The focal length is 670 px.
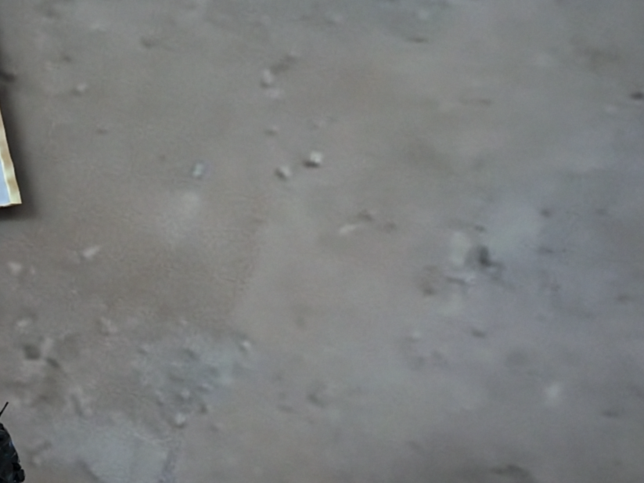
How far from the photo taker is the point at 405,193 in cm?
34.9

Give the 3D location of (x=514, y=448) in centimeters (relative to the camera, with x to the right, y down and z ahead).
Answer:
(10.4, 11.2, 35.3)

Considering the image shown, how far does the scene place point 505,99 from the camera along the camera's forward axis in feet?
1.13

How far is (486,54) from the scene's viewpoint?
34.3cm

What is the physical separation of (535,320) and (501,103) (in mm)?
115

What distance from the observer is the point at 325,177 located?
351mm

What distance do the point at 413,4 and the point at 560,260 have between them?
0.504ft

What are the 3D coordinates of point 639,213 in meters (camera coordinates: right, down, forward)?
(0.167, -0.015, 0.344)

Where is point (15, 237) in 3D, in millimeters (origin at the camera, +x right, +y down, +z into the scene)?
(-162, -2, 359)

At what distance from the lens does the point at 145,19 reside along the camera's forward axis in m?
0.35

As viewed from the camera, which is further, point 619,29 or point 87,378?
point 87,378

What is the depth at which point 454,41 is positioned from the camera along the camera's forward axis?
34.3 centimetres

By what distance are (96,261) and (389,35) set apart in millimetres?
194

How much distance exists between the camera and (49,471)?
14.45 inches

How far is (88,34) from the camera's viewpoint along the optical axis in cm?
35.1

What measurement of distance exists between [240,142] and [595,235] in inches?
7.59

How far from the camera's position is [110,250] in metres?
0.36

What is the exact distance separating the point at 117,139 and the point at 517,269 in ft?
0.72

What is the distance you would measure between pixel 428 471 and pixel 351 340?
83 mm
